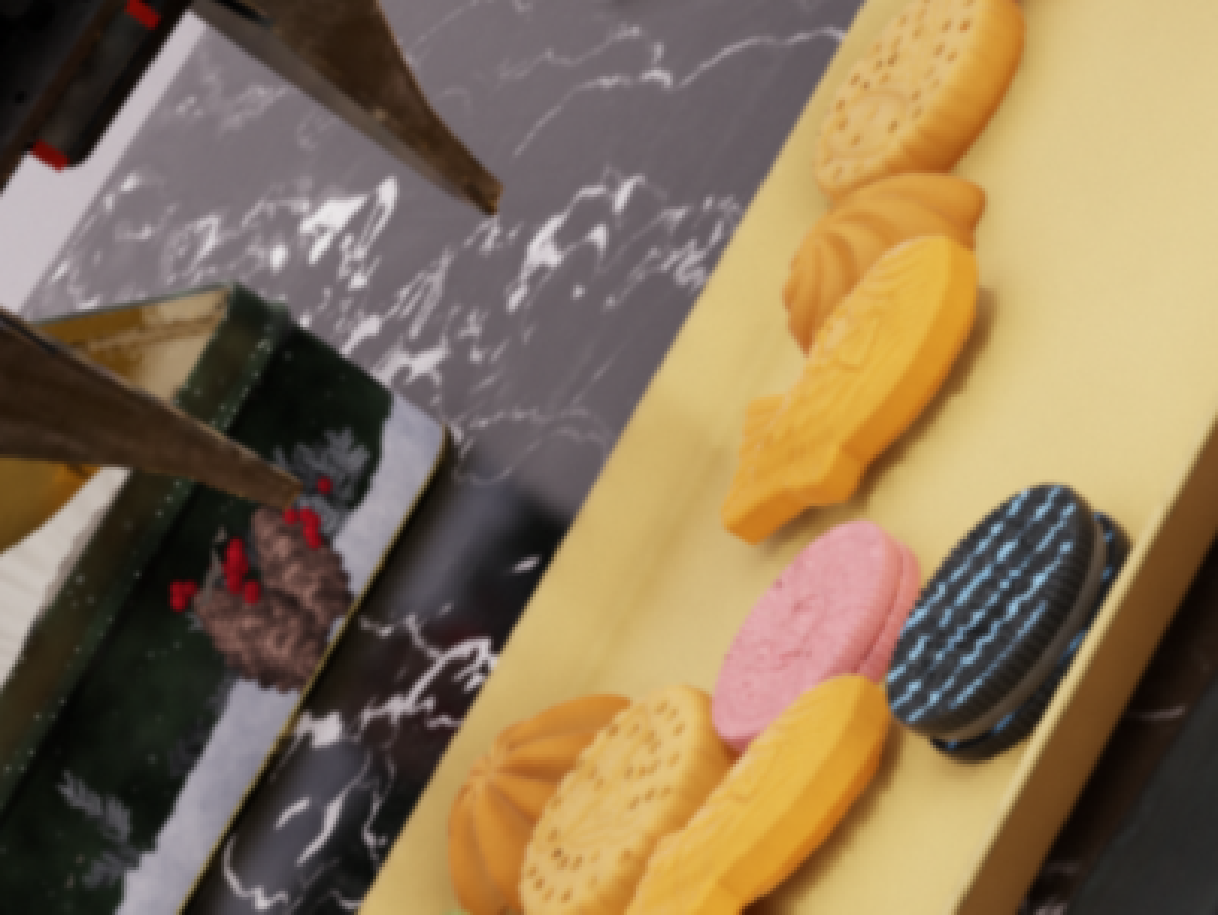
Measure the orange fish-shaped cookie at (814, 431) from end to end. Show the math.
Real size ≈ 6.6 cm
Edge pixels: (727, 532), (972, 253)
Size in pixels = √((972 - 727)² + (532 - 253)²) = 371 px
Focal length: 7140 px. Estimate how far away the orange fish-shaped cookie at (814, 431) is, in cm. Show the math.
Distance = focal length · real size / size in pixels = 7140 · 6.6 / 371 = 127.0 cm
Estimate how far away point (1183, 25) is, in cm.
124.4
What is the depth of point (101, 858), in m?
1.397
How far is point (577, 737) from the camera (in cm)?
125.6
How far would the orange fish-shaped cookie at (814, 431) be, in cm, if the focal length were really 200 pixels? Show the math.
Distance = focal length · real size / size in pixels = 200 · 6.6 / 371 = 3.6 cm
